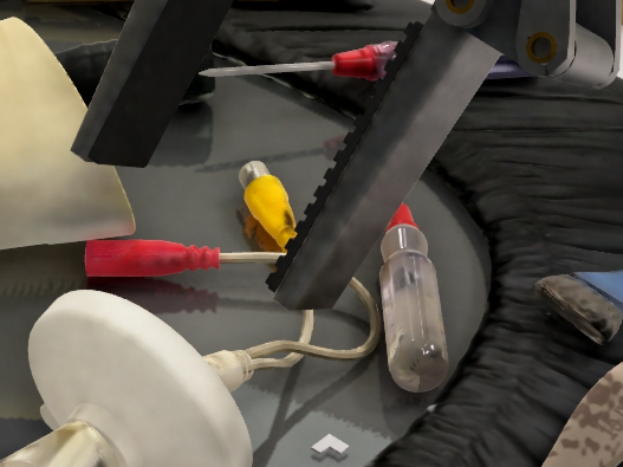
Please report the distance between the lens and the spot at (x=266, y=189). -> around 57.6cm
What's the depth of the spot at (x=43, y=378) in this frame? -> around 46.8cm
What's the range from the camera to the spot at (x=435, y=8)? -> around 36.9cm
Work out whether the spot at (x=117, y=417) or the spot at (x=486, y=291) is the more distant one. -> the spot at (x=486, y=291)
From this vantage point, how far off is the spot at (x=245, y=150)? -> around 61.6cm
